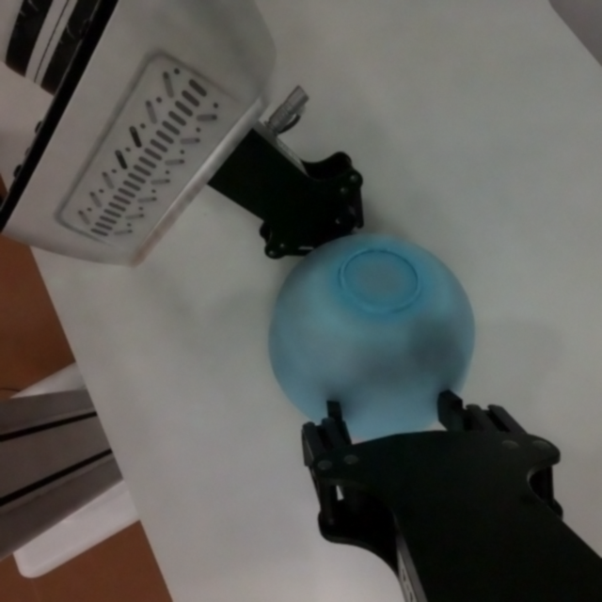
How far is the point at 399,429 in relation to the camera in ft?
0.655

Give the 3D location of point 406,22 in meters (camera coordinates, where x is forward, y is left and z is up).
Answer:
(0.341, -0.110, 0.290)

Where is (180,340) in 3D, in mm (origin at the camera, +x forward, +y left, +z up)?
(290, 107, -35)

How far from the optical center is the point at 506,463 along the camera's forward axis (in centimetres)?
11.2

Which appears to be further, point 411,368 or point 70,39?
point 411,368

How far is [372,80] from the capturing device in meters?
0.330

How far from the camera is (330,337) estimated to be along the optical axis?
0.182 meters

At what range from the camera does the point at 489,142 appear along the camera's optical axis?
1.032ft

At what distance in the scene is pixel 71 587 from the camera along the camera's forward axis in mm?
923

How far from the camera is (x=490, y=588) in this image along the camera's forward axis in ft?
0.232

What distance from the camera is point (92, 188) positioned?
92 millimetres

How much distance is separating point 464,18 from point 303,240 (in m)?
0.312

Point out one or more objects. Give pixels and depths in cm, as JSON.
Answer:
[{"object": "blue bowl", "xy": [388, 309], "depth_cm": 17.9}]

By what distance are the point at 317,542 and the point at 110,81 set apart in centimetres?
30.9

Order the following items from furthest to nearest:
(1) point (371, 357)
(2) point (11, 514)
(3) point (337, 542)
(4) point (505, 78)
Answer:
(2) point (11, 514)
(4) point (505, 78)
(1) point (371, 357)
(3) point (337, 542)

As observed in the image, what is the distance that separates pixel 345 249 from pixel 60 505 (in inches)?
22.00

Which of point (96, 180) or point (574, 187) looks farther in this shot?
point (574, 187)

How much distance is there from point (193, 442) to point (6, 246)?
1.266m
